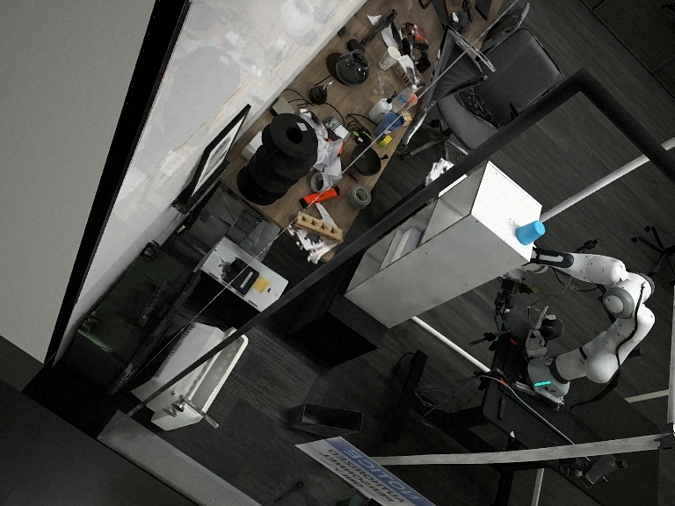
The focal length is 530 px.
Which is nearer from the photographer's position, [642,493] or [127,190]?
[127,190]

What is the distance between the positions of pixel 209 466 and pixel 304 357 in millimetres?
747

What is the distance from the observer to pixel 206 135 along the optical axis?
1.486m

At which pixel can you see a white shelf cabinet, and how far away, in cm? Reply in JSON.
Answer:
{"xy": [490, 248], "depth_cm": 198.8}

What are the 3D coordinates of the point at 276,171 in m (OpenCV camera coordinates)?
(-0.235, -0.313, 2.051)

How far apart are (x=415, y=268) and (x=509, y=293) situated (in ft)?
1.418

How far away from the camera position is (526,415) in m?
2.354

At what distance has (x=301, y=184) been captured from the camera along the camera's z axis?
2.450 m

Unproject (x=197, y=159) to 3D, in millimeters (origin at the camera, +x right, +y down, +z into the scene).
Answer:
(-439, -293, 1668)

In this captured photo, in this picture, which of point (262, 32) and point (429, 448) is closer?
point (262, 32)

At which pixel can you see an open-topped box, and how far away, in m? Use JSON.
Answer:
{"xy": [332, 425], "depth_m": 2.838}

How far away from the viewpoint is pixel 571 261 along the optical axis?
2.060m

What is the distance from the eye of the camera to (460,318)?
3637 mm

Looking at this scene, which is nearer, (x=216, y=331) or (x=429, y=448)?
(x=216, y=331)

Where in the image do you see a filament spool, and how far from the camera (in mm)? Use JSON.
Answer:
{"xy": [278, 181], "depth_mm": 2123}

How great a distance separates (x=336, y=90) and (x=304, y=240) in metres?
0.954

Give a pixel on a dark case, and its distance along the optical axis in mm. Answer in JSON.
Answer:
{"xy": [140, 325], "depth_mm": 1975}

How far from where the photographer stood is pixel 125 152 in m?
1.015

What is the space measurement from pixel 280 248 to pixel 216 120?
169.2 cm

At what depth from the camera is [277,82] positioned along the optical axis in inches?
82.80

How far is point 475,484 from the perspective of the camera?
10.408ft
